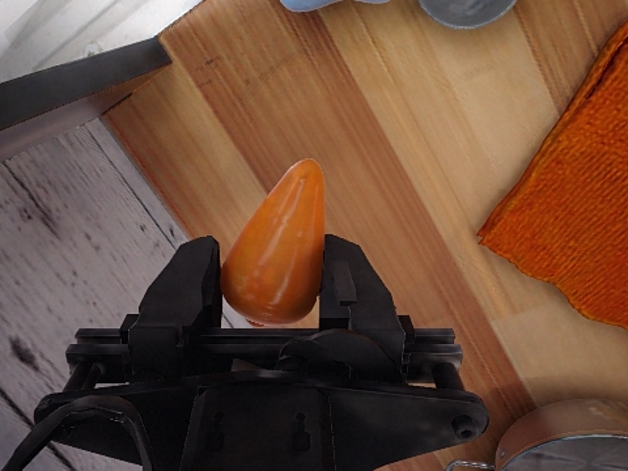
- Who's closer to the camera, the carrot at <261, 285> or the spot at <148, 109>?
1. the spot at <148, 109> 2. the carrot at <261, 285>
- 2.
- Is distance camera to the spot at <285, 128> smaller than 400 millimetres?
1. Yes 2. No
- 1.
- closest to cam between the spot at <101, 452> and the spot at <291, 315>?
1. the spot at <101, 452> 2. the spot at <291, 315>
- 1.
